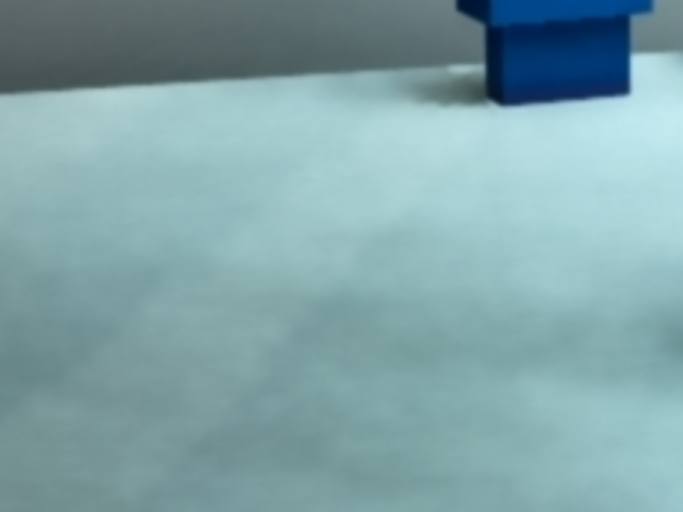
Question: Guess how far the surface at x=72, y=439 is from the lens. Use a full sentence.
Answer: The surface at x=72, y=439 lies at roughly 15.3 centimetres from the camera.

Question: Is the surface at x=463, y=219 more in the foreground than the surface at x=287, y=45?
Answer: yes

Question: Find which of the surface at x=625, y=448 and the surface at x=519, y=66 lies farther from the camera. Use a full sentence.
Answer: From the camera's viewpoint, the farther of the surface at x=625, y=448 and the surface at x=519, y=66 is the surface at x=519, y=66.

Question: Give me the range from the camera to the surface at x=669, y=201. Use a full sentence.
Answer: Measured from the camera, the surface at x=669, y=201 is 20.8 centimetres away.

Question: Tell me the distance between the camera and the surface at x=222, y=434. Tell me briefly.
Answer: The surface at x=222, y=434 sits 15.2 centimetres from the camera.

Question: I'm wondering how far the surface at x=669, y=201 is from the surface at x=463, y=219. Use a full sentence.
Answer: The distance from the surface at x=463, y=219 to the surface at x=669, y=201 is 2.1 centimetres.

